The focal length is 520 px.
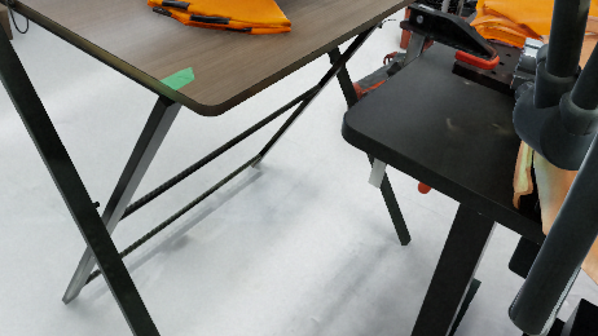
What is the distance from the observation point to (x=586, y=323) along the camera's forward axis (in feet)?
3.199

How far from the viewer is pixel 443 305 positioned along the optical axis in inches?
33.84

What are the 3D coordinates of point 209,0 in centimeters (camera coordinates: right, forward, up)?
(-11.9, 66.0, 22.3)

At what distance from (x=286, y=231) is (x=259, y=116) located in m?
0.496

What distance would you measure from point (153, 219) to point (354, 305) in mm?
533

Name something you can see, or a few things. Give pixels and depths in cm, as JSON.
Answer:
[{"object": "clamp", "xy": [458, 30], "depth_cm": 50.4}, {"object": "orange folded cloth", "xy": [194, 10], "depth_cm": 63.2}]

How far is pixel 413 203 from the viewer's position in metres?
1.470

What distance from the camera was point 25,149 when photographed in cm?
147.7

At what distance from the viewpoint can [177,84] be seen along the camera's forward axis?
53.1 cm

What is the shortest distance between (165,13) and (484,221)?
51.2cm

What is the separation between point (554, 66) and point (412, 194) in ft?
4.095

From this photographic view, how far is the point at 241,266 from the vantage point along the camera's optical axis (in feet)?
4.115

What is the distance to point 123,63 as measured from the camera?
0.558 m

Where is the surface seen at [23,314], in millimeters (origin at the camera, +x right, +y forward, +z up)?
(-555, 1115, -286)

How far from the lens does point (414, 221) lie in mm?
1419
